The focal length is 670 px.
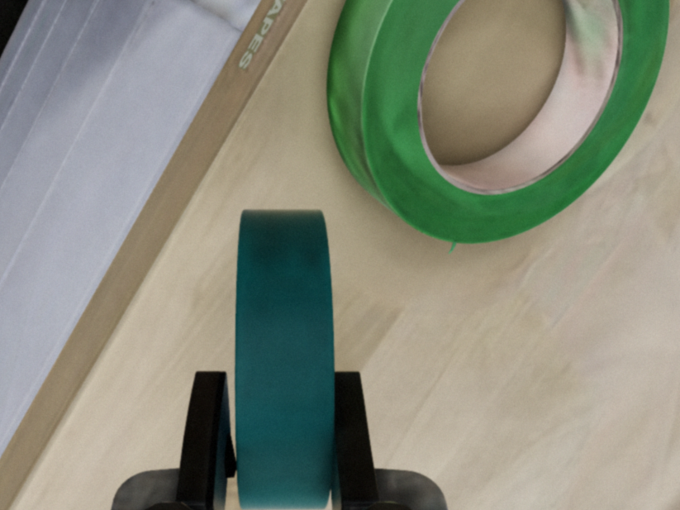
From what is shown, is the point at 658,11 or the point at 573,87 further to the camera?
the point at 573,87

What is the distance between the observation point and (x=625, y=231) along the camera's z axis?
32.2cm

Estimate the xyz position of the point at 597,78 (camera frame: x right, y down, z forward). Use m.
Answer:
(0.091, -0.062, 0.246)

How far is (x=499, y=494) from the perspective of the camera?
381 millimetres

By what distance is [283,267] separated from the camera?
13.9 cm

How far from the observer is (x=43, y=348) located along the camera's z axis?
0.950ft

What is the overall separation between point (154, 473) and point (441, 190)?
0.141 m

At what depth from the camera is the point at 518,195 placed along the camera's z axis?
24.7 centimetres

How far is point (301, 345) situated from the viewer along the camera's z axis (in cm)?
13.3

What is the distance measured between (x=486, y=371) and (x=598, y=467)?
5.40 inches

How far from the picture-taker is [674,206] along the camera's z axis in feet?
1.078

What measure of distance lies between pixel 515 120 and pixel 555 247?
0.071m

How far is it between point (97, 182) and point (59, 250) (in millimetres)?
40

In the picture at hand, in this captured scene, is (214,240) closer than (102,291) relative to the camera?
Yes

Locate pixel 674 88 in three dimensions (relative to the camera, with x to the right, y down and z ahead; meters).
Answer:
(0.139, -0.070, 0.293)

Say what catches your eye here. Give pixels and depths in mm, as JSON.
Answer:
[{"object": "green tape", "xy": [601, 11], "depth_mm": 233}, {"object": "teal tape roll", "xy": [287, 242], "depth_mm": 144}]

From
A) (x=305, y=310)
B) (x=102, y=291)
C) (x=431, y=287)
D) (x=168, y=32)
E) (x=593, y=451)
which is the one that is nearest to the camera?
(x=305, y=310)

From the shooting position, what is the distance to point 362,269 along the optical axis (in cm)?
26.5
